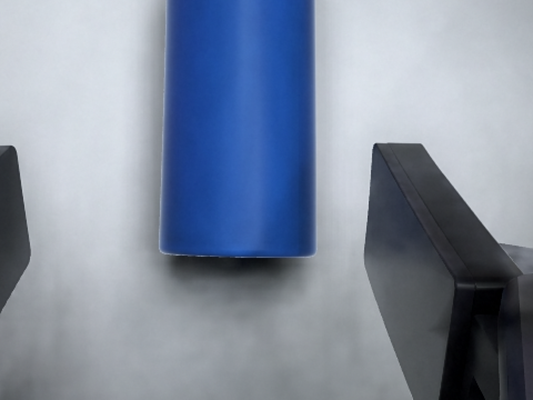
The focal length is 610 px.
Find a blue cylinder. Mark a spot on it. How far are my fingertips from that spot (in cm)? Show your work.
Where the fingertips would meet: pixel (198, 194), depth ≈ 9.9 cm
Blue cylinder: pixel (251, 109), depth ≈ 10.4 cm
Ahead = object depth − fingertip depth = 10.4 − 9.9 = 0.5 cm
Right of the fingertips ≈ 0.9 cm
Down from the fingertips ≈ -1.4 cm
Total distance = √(ahead² + right² + down²) = √(0.5² + 0.9² + (-1.4)²) = 1.7 cm
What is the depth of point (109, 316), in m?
0.129
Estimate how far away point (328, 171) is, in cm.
13.3
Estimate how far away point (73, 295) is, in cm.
13.0
